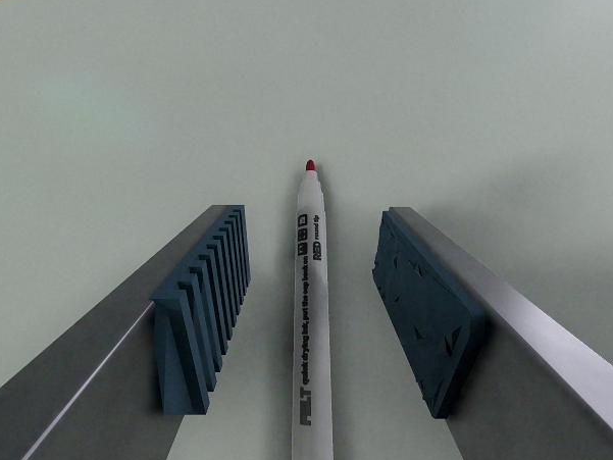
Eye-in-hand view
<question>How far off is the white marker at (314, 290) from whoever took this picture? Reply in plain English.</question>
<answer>That's 92 mm.</answer>
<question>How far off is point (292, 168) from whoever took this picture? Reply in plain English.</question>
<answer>That's 124 mm.</answer>
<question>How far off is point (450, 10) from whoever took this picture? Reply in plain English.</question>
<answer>That's 169 mm.</answer>
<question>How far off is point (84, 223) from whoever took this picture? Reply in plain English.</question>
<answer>That's 113 mm.</answer>
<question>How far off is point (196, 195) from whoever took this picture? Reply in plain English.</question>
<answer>That's 119 mm.</answer>
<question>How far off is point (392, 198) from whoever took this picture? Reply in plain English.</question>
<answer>That's 120 mm.</answer>
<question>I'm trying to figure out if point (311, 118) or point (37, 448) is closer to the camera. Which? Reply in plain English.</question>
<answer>Point (37, 448) is the nearer one.</answer>
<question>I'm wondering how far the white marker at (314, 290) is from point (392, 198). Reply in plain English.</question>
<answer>~58 mm</answer>
